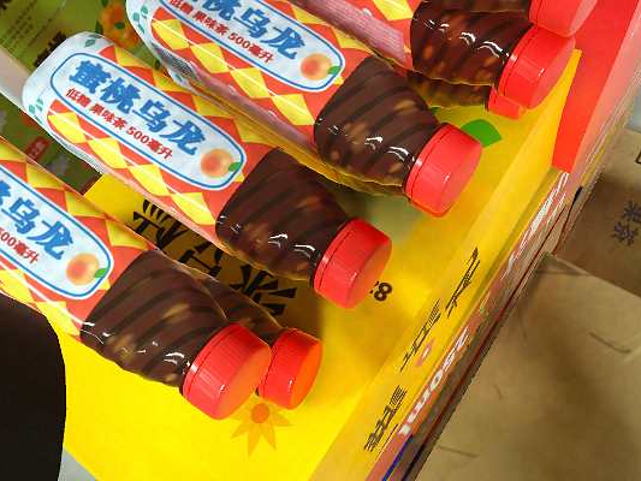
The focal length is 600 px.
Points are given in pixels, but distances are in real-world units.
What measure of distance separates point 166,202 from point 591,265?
79.4 centimetres

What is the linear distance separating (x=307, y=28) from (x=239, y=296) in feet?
0.461

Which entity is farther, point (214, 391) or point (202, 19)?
point (202, 19)

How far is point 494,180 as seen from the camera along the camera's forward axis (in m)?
0.342

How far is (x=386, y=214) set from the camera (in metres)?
0.360

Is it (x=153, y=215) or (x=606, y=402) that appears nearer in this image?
(x=153, y=215)

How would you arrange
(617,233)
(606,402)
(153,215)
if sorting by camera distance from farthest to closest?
(617,233) → (606,402) → (153,215)

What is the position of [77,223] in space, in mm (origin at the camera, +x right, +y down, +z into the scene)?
(-110, -8, 276)

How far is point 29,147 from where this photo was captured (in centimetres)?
106.5

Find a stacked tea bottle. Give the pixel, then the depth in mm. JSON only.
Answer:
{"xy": [295, 76], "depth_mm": 285}

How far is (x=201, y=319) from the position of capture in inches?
10.26

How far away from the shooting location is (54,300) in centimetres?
26.4

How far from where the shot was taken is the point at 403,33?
29.7cm

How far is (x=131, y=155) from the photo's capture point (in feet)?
0.937

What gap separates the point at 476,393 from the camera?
50.4 cm

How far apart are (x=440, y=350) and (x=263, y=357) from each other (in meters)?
0.234

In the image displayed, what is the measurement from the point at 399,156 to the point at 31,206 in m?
0.172

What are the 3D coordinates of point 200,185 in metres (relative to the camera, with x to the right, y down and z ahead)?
(-0.054, -0.025, 0.273)
